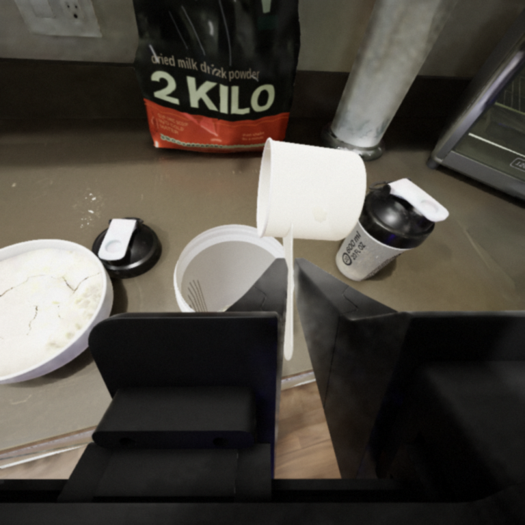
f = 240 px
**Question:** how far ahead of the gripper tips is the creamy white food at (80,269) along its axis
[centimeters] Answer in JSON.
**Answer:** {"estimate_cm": 17.0}

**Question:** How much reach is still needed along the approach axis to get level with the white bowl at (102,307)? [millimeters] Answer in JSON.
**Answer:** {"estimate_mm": 125}

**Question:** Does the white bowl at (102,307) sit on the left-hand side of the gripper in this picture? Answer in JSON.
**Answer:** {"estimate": true}

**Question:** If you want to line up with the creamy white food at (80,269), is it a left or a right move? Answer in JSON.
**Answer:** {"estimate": "left"}

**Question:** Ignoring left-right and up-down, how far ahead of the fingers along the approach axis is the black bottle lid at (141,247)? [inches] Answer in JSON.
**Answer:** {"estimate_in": 9.3}

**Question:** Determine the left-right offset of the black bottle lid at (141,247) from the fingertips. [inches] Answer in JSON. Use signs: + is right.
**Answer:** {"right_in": -7.5}

